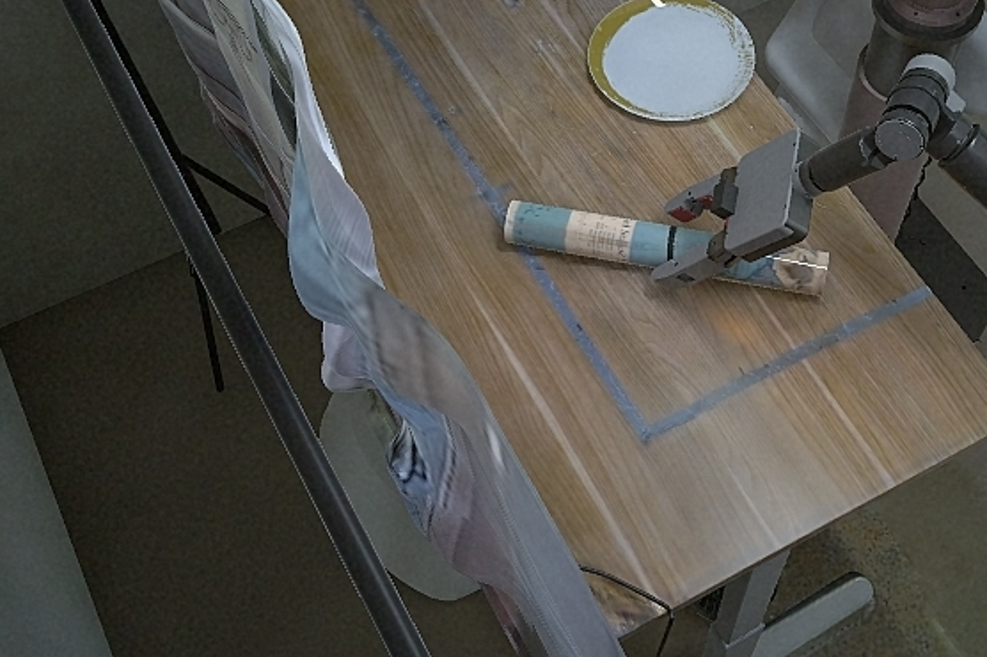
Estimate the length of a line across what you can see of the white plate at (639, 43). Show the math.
Real span ≈ 26.0 cm
Opposite edges: (587, 56), (754, 56)
Apparent span = 754 − 587 = 167 px
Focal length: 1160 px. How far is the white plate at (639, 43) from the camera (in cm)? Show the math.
Distance = focal length × real span / apparent span = 1160 × 26.0 / 167 = 180.6 cm
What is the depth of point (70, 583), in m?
2.253
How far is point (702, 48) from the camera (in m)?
1.838
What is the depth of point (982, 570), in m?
2.362
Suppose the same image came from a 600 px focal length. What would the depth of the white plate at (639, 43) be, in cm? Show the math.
Distance = focal length × real span / apparent span = 600 × 26.0 / 167 = 93.4 cm
